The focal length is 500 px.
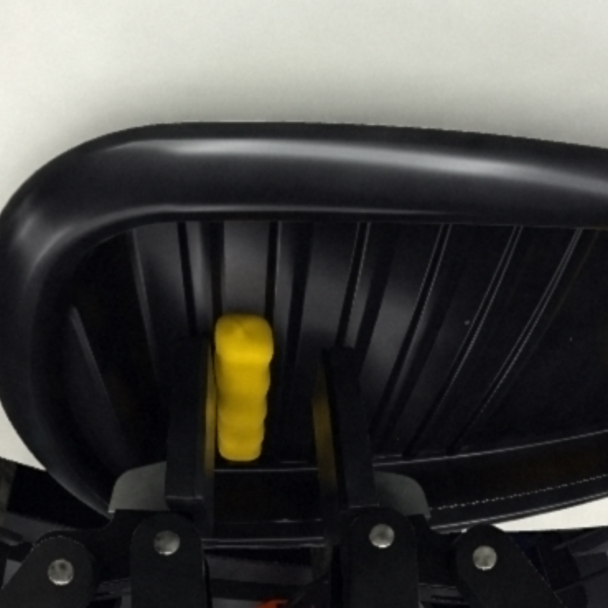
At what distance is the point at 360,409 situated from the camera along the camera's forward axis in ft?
0.318

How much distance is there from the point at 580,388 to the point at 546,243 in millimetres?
79

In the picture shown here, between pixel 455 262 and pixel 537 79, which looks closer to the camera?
pixel 537 79

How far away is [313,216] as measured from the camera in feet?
0.193

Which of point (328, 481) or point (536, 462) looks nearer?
point (328, 481)

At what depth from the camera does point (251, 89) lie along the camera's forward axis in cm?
7.5

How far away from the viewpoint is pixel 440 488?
17.0 cm

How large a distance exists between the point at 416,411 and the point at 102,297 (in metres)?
0.101

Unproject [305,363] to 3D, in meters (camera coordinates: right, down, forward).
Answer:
(0.001, 0.015, 0.125)

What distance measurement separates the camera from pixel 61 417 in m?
0.095

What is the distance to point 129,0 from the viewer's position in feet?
0.202

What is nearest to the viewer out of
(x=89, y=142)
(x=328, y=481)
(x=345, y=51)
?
(x=89, y=142)

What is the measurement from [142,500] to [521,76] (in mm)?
103

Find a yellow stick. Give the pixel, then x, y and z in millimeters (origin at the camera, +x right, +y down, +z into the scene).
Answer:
(236, 424), at (-16, 30, 120)

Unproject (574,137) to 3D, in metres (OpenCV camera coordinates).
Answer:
(0.056, -0.032, 0.087)

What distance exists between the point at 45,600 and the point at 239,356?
0.196 ft

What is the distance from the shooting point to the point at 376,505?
83 millimetres

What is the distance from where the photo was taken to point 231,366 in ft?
0.335
